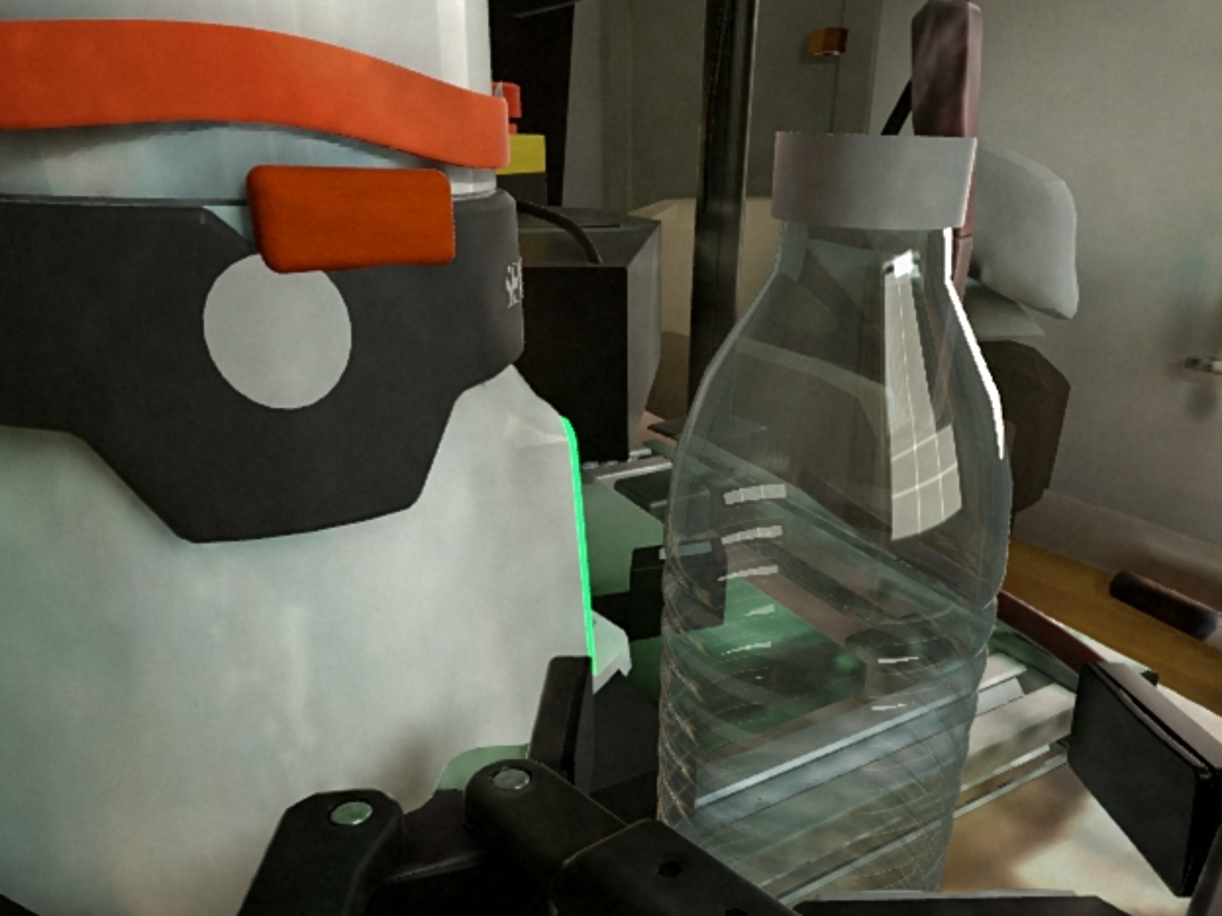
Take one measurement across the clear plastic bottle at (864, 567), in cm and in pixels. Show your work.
Actual size: about 5.5 cm
Edge pixels: (665, 552), (1003, 579)
Size in pixels = sqrt((1003 - 665)^2 + (579 - 552)^2) = 339 px
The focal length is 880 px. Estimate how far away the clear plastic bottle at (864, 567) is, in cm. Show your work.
Distance from the camera = focal length * actual size / size in pixels = 880 * 5.5 / 339 = 14.3 cm
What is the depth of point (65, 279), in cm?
13.2
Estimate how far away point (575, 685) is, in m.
0.141
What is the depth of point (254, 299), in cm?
13.9
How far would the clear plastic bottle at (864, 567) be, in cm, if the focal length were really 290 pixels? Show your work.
Distance from the camera = focal length * actual size / size in pixels = 290 * 5.5 / 339 = 4.7 cm
